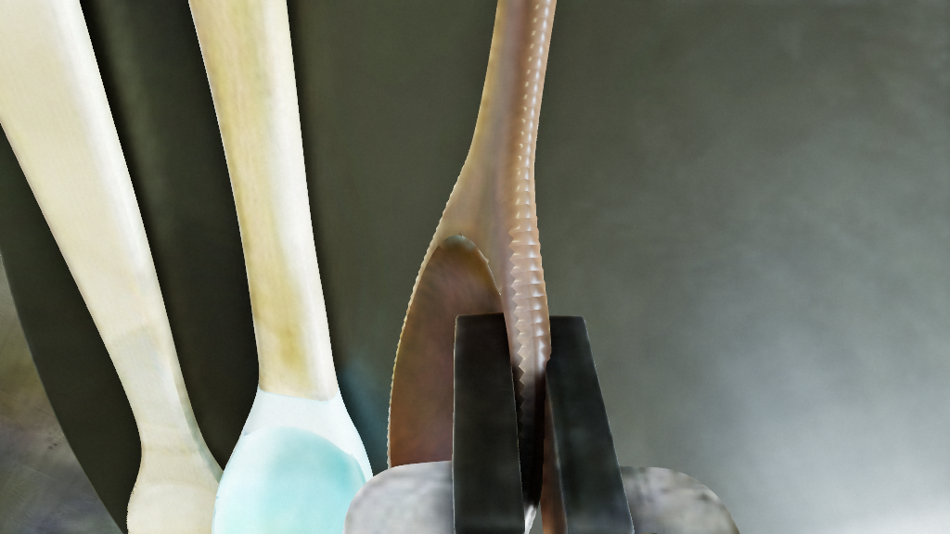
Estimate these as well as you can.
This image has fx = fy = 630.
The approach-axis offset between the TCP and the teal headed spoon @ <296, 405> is 2.6 inches.
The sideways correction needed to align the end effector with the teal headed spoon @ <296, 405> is 2.5 inches left.
